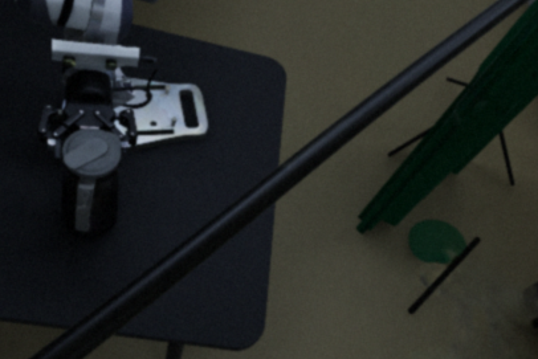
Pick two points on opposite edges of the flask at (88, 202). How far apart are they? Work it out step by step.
True size ~ 8.9 cm
Edges: (62, 202), (117, 202)
Size in the image = 117 - 62 = 55 px
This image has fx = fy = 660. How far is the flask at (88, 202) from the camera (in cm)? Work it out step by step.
Distance from the camera = focal length * true size / size in the image = 660 * 8.9 / 55 = 106.8 cm
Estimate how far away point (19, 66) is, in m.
1.333
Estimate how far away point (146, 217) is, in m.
1.264
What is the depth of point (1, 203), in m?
1.190
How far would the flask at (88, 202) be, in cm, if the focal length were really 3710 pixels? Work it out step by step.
Distance from the camera = focal length * true size / size in the image = 3710 * 8.9 / 55 = 600.3 cm
